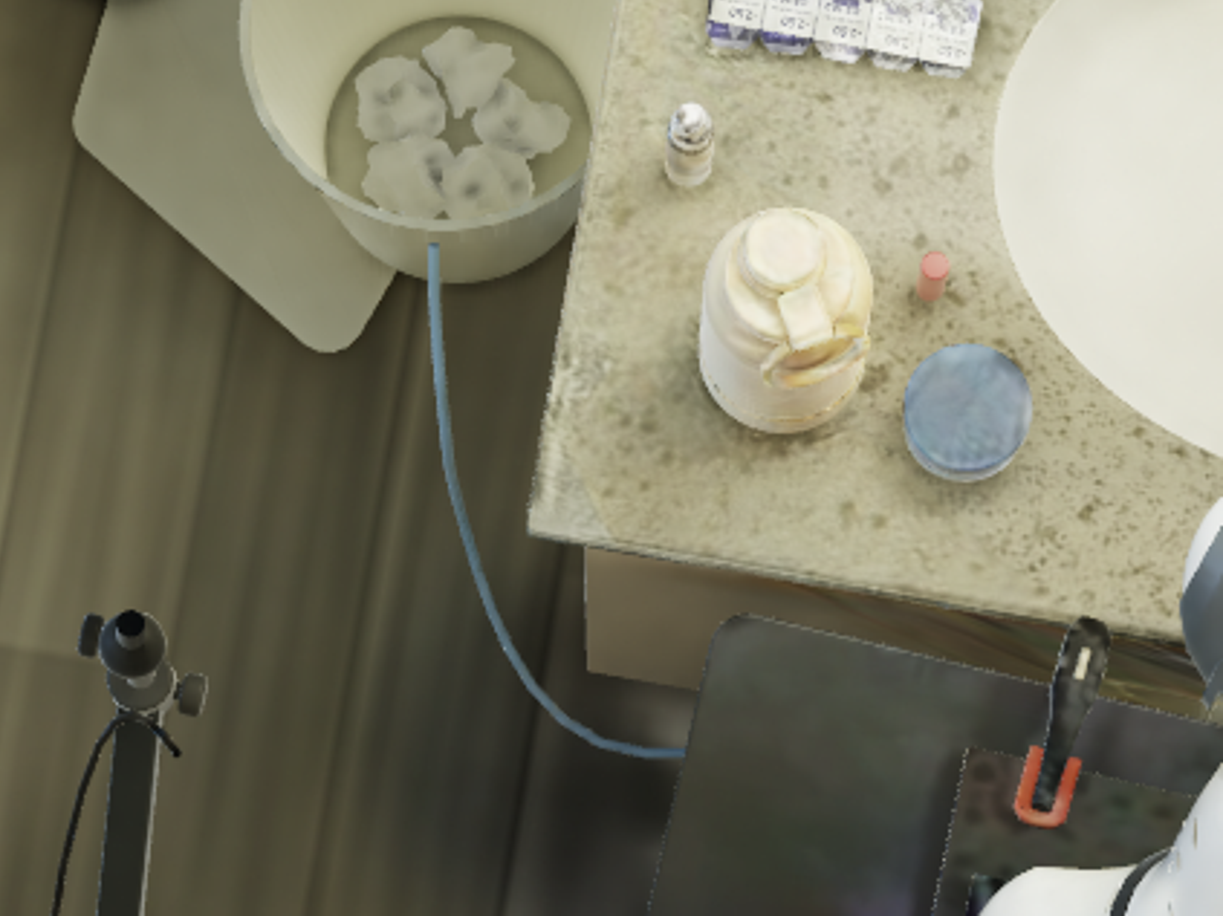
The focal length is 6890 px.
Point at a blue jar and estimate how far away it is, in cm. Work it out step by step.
Pixel: (961, 388)
Edges: (967, 343), (967, 481)
Size in the image = 481 - 343 = 138 px
Actual size ≈ 7.8 cm
Distance from the camera = focal length × actual size / size in the image = 6890 × 7.8 / 138 = 389.4 cm
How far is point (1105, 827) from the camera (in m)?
3.776
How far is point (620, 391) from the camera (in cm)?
385.9
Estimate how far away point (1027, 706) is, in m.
3.808
